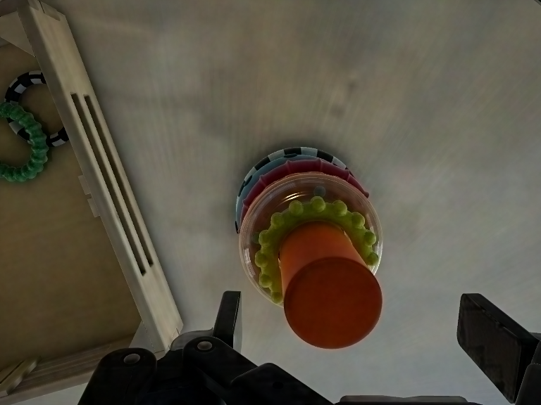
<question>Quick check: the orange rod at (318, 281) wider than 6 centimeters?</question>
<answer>nope</answer>
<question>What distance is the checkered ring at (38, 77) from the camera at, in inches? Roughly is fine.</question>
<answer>12 inches</answer>
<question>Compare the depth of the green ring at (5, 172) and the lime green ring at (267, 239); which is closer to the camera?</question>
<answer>the lime green ring</answer>
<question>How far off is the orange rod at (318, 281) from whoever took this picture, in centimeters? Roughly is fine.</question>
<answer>15 centimeters</answer>
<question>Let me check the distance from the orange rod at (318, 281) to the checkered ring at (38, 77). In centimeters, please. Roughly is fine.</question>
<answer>29 centimeters</answer>
